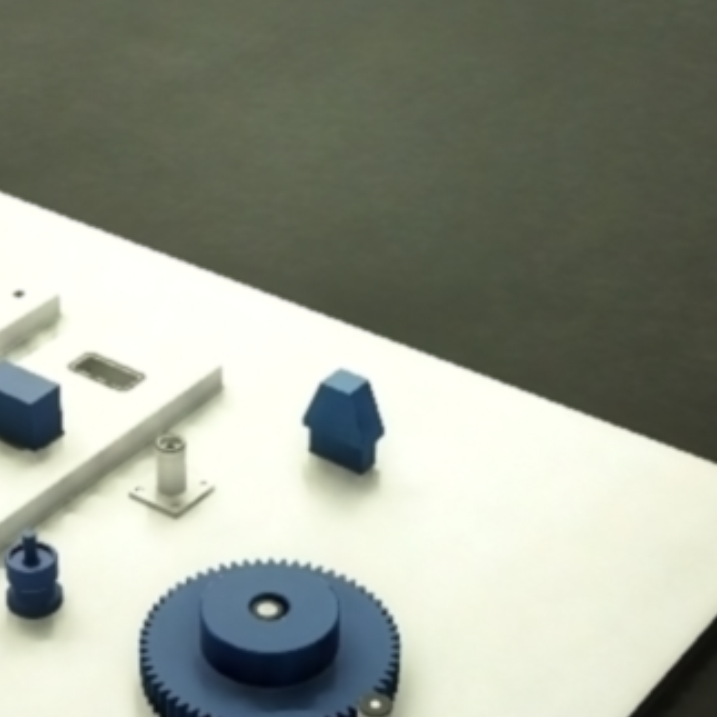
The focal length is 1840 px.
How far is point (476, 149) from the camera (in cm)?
67.7
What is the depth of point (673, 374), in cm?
55.5
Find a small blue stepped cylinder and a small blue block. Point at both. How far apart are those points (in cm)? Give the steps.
Small blue stepped cylinder: at (27, 593), depth ~ 46.1 cm
Small blue block: at (351, 413), depth ~ 49.7 cm
Offset in the image plane ~ 9.7 cm
Depth offset = 49.7 - 46.1 = 3.6 cm
Straight-line distance = sqrt(offset in the image plane**2 + depth offset**2) = sqrt(9.7**2 + 3.6**2) = 10.3 cm
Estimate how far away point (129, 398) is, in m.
0.527
